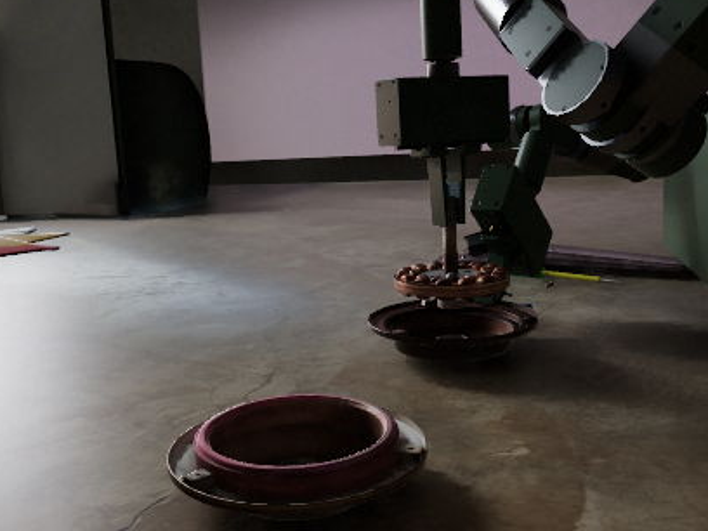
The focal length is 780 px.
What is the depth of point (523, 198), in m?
0.990
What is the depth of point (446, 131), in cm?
84.7
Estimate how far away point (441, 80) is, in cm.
83.7
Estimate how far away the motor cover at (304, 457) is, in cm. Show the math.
Physical span ~ 19.5 cm
Endpoints: (166, 457), (426, 457)
Apparent span = 426 - 166 = 260 px
Depth = focal length * physical span / apparent span = 780 * 19.5 / 260 = 58.5 cm
